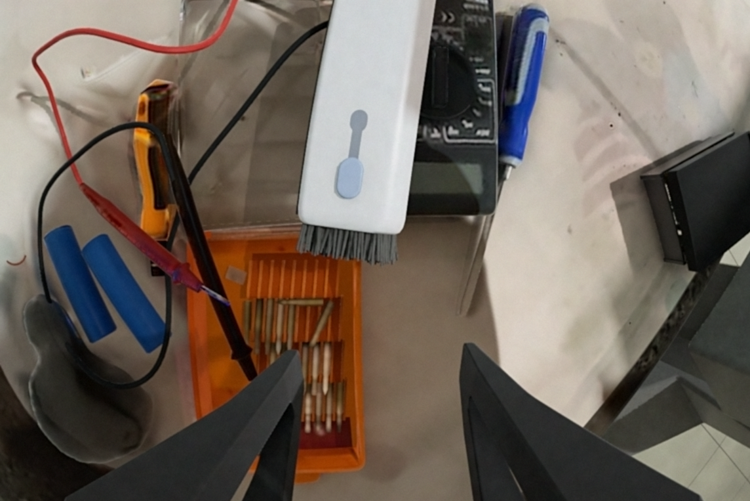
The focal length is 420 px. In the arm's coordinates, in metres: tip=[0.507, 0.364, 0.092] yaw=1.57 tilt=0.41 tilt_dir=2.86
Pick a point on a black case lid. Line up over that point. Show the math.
Black case lid: pixel (724, 179)
Going straight down, the gripper lands at: (362, 294)
Error right in the image: about 0.215 m
Error up in the image: about 0.066 m
Image right, in the arm's axes = (cos(yaw), sin(yaw)) = (cos(1.57), sin(1.57)) = (0.001, 1.000)
Image up, in the arm's axes = (-sin(yaw), cos(yaw)) = (-1.000, 0.001)
Move = error right * image right + error up * image up = 0.215 * (0.001, 1.000) + 0.066 * (-1.000, 0.001) = (-0.066, 0.215) m
Target = tip + move = (0.507, 0.364) + (-0.066, 0.215) = (0.441, 0.579) m
Length of the move = sqrt((-0.066)^2 + 0.215^2) = 0.225 m
Already lined up (within 0.02 m)? 0.225 >= 0.02, so no
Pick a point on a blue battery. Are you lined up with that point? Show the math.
Blue battery: pixel (145, 331)
Going straight down, the gripper lands at: (362, 294)
Error right in the image: about -0.110 m
Error up in the image: about -0.016 m
Image right, in the arm's axes = (cos(yaw), sin(yaw)) = (cos(1.57), sin(1.57)) = (0.001, 1.000)
Image up, in the arm's axes = (-sin(yaw), cos(yaw)) = (-1.000, 0.001)
Move = error right * image right + error up * image up = -0.110 * (0.001, 1.000) + (-0.016) * (-1.000, 0.001) = (0.016, -0.110) m
Target = tip + move = (0.507, 0.364) + (0.016, -0.110) = (0.523, 0.254) m
Length of the move = sqrt(0.016^2 + (-0.110)^2) = 0.111 m
Lined up (within 0.02 m)? 0.111 >= 0.02, so no
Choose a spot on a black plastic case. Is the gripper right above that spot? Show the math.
Black plastic case: pixel (667, 240)
Going straight down, the gripper lands at: (362, 294)
Error right in the image: about 0.186 m
Error up in the image: about 0.026 m
Image right, in the arm's axes = (cos(yaw), sin(yaw)) = (cos(1.57), sin(1.57)) = (0.001, 1.000)
Image up, in the arm's axes = (-sin(yaw), cos(yaw)) = (-1.000, 0.001)
Move = error right * image right + error up * image up = 0.186 * (0.001, 1.000) + 0.026 * (-1.000, 0.001) = (-0.026, 0.186) m
Target = tip + move = (0.507, 0.364) + (-0.026, 0.186) = (0.481, 0.550) m
Length of the move = sqrt((-0.026)^2 + 0.186^2) = 0.188 m
Lined up (within 0.02 m)? 0.188 >= 0.02, so no
